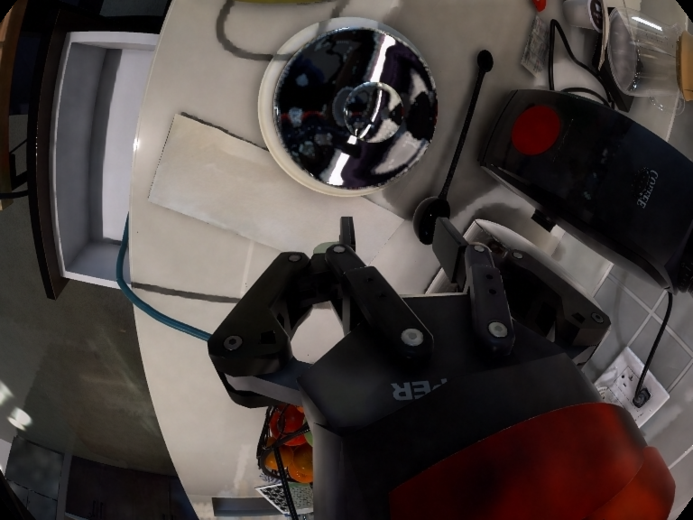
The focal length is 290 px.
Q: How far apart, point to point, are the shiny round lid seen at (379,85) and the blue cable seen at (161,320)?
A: 10.5 inches.
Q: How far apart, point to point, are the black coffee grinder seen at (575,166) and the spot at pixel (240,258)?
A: 11.8 inches.
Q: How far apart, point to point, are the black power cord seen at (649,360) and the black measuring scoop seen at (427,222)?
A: 12.8 inches.
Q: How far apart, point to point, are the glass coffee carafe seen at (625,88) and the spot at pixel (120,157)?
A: 28.3 inches.
